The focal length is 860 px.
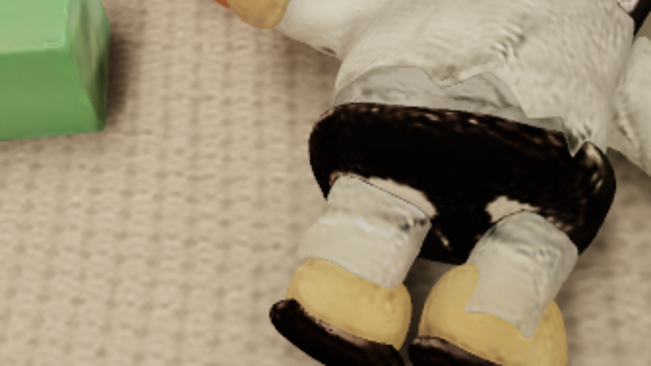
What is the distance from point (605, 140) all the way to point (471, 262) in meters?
0.05

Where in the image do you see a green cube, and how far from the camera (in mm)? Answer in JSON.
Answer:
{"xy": [18, 37], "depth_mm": 254}

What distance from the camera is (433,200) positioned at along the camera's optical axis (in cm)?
23.1

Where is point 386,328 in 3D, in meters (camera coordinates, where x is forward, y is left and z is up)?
(0.222, -0.015, -0.037)

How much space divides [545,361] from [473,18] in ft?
0.29

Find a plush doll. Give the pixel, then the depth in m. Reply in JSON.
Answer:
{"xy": [438, 124], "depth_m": 0.222}

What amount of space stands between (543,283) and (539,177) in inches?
1.05

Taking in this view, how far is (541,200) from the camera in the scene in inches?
9.10

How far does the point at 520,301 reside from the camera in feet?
0.72

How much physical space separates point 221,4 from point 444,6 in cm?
11.8

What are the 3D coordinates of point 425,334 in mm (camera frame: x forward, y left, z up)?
(236, -26, -40)

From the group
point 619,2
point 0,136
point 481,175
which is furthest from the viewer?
point 0,136

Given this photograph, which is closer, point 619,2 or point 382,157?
point 382,157

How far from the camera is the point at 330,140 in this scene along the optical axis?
0.789 feet

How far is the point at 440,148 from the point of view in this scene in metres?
0.22

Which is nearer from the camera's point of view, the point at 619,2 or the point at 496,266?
the point at 496,266

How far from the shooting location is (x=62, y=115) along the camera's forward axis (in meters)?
0.28

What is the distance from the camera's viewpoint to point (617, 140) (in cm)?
25.7

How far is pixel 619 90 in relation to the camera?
24.7cm
